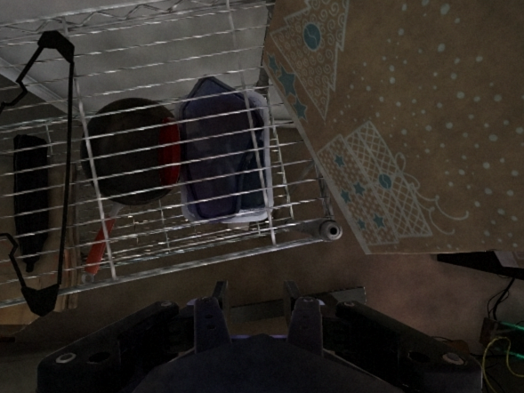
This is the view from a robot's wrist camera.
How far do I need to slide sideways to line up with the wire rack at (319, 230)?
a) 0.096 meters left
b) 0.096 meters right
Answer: b
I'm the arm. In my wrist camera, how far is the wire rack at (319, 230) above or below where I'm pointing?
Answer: 0.020 meters up
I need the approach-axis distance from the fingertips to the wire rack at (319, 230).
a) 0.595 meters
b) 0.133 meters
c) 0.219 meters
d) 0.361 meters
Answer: c
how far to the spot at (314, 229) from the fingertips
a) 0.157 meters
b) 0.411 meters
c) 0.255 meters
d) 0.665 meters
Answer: c
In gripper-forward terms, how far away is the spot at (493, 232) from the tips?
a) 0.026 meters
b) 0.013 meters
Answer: a
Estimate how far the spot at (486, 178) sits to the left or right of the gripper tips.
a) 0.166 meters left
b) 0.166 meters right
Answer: b
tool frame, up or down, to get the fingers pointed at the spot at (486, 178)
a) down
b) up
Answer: b
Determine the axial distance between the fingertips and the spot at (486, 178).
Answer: 0.018 meters
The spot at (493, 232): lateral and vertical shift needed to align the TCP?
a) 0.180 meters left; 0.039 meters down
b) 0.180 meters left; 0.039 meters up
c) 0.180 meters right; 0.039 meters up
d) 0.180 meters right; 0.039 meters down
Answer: c
